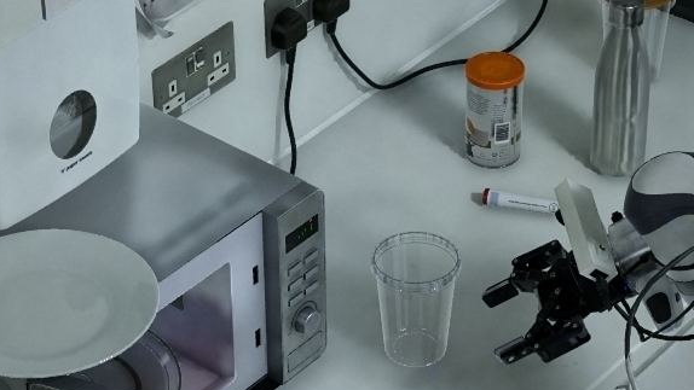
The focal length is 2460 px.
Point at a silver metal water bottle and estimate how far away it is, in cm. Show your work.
Location: (614, 123)
Edges: (593, 99), (649, 102)
Span in the image = sqrt((649 - 593)^2 + (102 - 99)^2) = 56 px
Real span ≈ 6.9 cm
Distance from the camera = focal length * real span / span in the image = 2460 * 6.9 / 56 = 303.1 cm
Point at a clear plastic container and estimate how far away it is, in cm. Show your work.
Location: (429, 258)
Edges: (415, 231), (415, 366)
Span in the image = 366 - 231 = 135 px
Real span ≈ 15.6 cm
Distance from the camera = focal length * real span / span in the image = 2460 * 15.6 / 135 = 284.3 cm
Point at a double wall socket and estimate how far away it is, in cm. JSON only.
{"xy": [180, 75], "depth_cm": 297.2}
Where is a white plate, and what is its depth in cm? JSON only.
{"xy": [110, 296], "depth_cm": 255.7}
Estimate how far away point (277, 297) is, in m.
2.743
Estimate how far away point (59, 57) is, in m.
2.567
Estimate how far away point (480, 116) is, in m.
3.123
